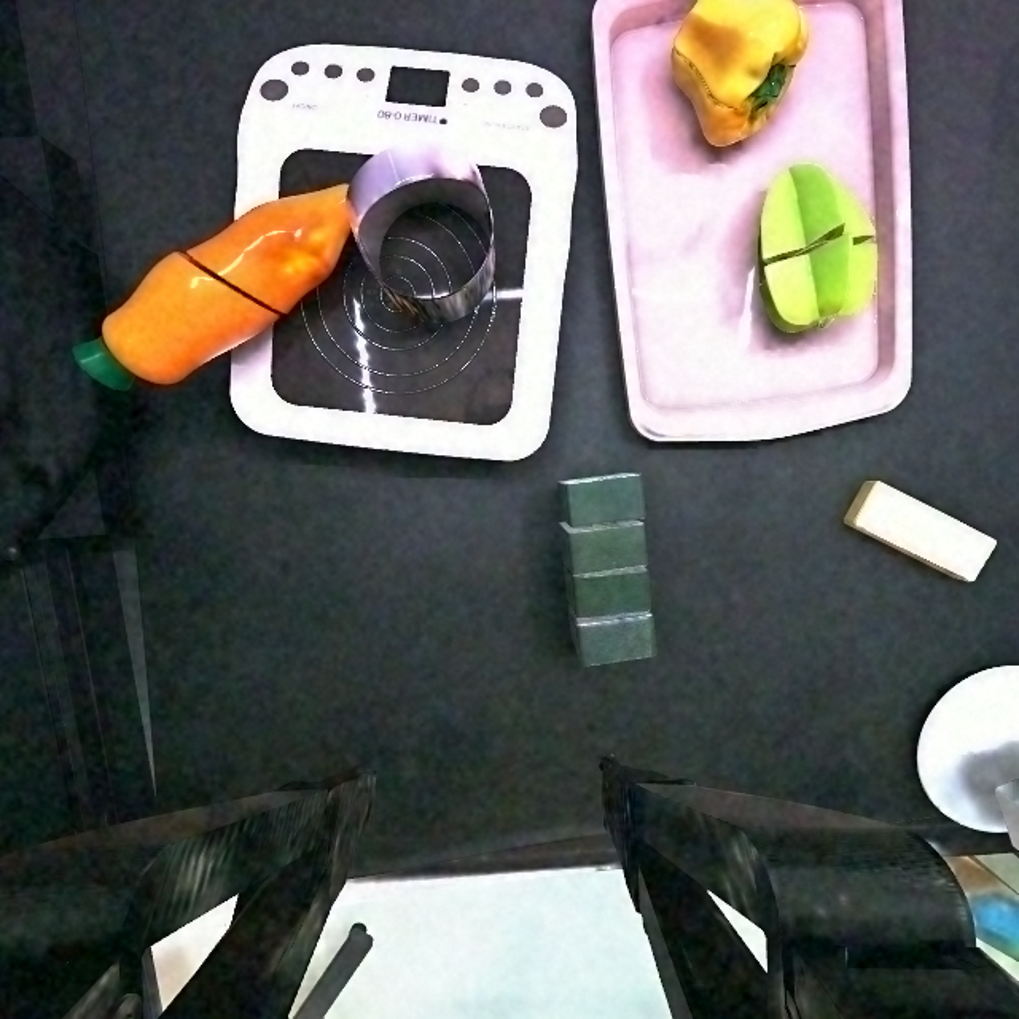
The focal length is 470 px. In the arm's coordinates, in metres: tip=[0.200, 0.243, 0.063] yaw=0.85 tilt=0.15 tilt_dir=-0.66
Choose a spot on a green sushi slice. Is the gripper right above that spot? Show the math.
Green sushi slice: at (636, 634)
Going straight down, the gripper lands at: (497, 609)
Gap right in the image ≈ 0.068 m
Gap up in the image ≈ 0.000 m
Image right, in the arm's axes = (cos(yaw), sin(yaw)) = (cos(0.85), sin(0.85)) = (0.660, 0.751)
Image up, in the arm's axes = (-sin(yaw), cos(yaw)) = (-0.751, 0.660)
Move = gap right × image right + gap up × image up = 0.068 × (0.660, 0.751) + 0.000 × (-0.751, 0.660) = (0.045, 0.051) m
New position = tip + move = (0.200, 0.243) + (0.045, 0.051) = (0.245, 0.294) m
Distance to move = √(0.045² + 0.051²) = 0.068 m
Lined up (within 0.02 m)? 0.068 ≥ 0.02, so no
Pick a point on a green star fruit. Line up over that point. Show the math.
Green star fruit: at (796, 304)
Going straight down, the gripper lands at: (497, 609)
Gap right in the image ≈ 0.140 m
Gap up in the image ≈ 0.156 m
Image right, in the arm's axes = (cos(yaw), sin(yaw)) = (cos(0.85), sin(0.85)) = (0.660, 0.751)
Image up, in the arm's axes = (-sin(yaw), cos(yaw)) = (-0.751, 0.660)
Move = gap right × image right + gap up × image up = 0.140 × (0.660, 0.751) + 0.156 × (-0.751, 0.660) = (-0.025, 0.208) m
New position = tip + move = (0.200, 0.243) + (-0.025, 0.208) = (0.175, 0.451) m
Distance to move = √((-0.025)² + 0.208²) = 0.209 m
Lined up already (within 0.02 m)? 0.209 ≥ 0.02, so no
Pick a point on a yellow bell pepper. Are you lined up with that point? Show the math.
Yellow bell pepper: at (723, 69)
Going straight down, the gripper lands at: (497, 609)
Gap right in the image ≈ 0.098 m
Gap up in the image ≈ 0.251 m
Image right, in the arm's axes = (cos(yaw), sin(yaw)) = (cos(0.85), sin(0.85)) = (0.660, 0.751)
Image up, in the arm's axes = (-sin(yaw), cos(yaw)) = (-0.751, 0.660)
Move = gap right × image right + gap up × image up = 0.098 × (0.660, 0.751) + 0.251 × (-0.751, 0.660) = (-0.124, 0.239) m
New position = tip + move = (0.200, 0.243) + (-0.124, 0.239) = (0.076, 0.482) m
Distance to move = √((-0.124)² + 0.239²) = 0.269 m
Lined up (within 0.02 m)? 0.269 ≥ 0.02, so no
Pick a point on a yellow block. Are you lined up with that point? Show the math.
Yellow block: at (943, 546)
Going straight down, the gripper lands at: (497, 609)
Gap right in the image ≈ 0.241 m
Gap up in the image ≈ 0.038 m
Image right, in the arm's axes = (cos(yaw), sin(yaw)) = (cos(0.85), sin(0.85)) = (0.660, 0.751)
Image up, in the arm's axes = (-sin(yaw), cos(yaw)) = (-0.751, 0.660)
Move = gap right × image right + gap up × image up = 0.241 × (0.660, 0.751) + 0.038 × (-0.751, 0.660) = (0.131, 0.206) m
New position = tip + move = (0.200, 0.243) + (0.131, 0.206) = (0.331, 0.449) m
Distance to move = √(0.131² + 0.206²) = 0.244 m
Lined up (within 0.02 m)? 0.244 ≥ 0.02, so no
